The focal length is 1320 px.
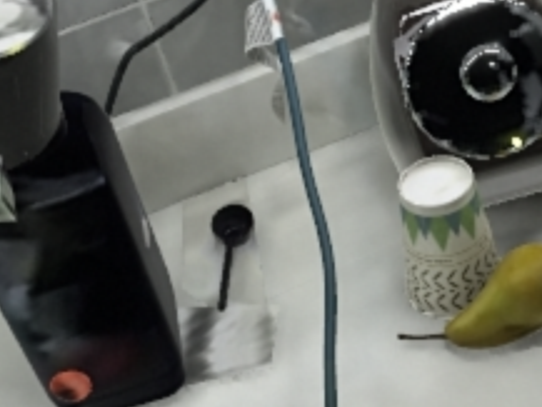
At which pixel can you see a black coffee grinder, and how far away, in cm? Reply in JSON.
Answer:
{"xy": [61, 258], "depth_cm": 97.2}

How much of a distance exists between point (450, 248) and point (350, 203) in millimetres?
197

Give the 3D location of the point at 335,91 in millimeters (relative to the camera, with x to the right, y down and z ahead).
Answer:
(62, -105, 1255)

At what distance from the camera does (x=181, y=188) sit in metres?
1.268

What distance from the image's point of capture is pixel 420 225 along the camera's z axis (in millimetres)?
1029

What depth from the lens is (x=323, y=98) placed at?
1.256m

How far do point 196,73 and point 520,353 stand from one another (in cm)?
40.4

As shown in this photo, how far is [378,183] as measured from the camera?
122.8 cm

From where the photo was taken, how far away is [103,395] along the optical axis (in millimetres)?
1067

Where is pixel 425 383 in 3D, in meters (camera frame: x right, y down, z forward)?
(0.122, 0.142, 1.031)

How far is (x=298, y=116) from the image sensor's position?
3.381 feet

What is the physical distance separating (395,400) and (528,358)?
4.32 inches

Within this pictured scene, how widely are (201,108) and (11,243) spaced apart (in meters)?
0.311

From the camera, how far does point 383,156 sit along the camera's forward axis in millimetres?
1256

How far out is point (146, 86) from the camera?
1.214 m
